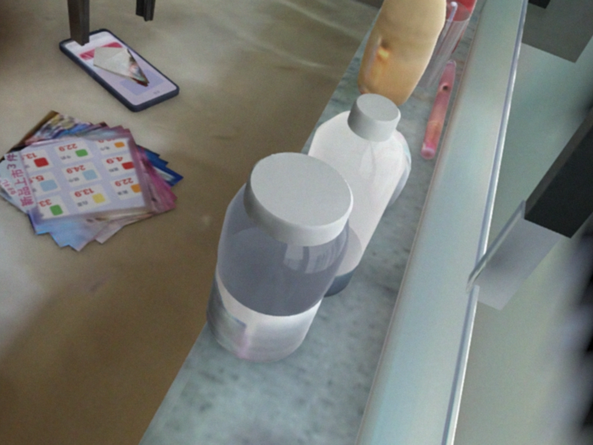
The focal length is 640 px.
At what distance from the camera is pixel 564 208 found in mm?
374

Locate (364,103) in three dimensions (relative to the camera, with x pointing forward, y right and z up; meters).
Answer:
(0.369, 0.039, 0.068)

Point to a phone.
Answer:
(138,101)

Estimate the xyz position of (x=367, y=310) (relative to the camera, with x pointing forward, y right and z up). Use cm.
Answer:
(46.2, 5.1, -6.3)

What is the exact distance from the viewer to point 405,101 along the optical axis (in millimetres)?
654

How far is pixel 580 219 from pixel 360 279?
16.2 cm

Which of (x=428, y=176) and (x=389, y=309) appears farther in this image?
(x=428, y=176)

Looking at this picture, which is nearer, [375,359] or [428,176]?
[375,359]

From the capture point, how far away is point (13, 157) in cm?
69.0

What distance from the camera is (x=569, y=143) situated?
1.188 feet

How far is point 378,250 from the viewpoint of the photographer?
19.86 inches

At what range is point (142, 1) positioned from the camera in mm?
821

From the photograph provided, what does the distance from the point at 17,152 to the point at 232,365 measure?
428 millimetres

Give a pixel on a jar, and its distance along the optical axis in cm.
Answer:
(272,304), 36.0 cm

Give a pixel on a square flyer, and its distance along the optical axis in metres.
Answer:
[78,181], 0.690 metres

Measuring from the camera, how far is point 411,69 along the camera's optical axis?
1.971ft

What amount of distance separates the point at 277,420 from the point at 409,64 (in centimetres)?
35.6

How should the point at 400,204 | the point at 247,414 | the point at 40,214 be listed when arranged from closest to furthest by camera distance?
the point at 247,414 → the point at 400,204 → the point at 40,214

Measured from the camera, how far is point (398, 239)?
1.700 ft

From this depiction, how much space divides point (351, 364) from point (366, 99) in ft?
0.572
